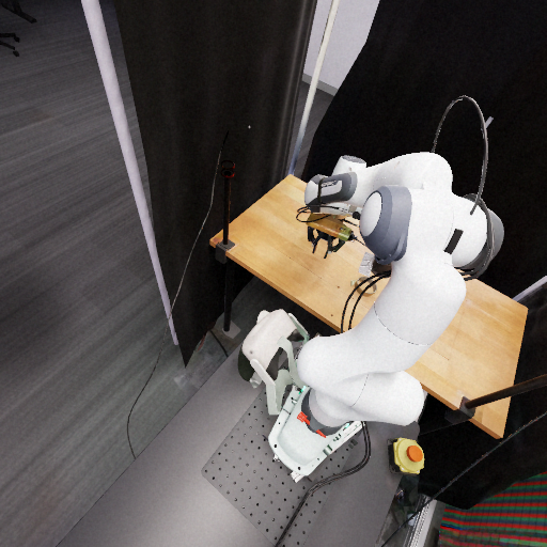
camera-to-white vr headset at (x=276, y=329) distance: 0.9 meters
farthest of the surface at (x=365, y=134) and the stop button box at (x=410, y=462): The surface at (x=365, y=134)
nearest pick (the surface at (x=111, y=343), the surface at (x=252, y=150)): The surface at (x=252, y=150)
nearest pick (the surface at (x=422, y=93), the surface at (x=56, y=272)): The surface at (x=422, y=93)
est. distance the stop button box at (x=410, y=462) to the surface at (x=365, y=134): 1.3 meters
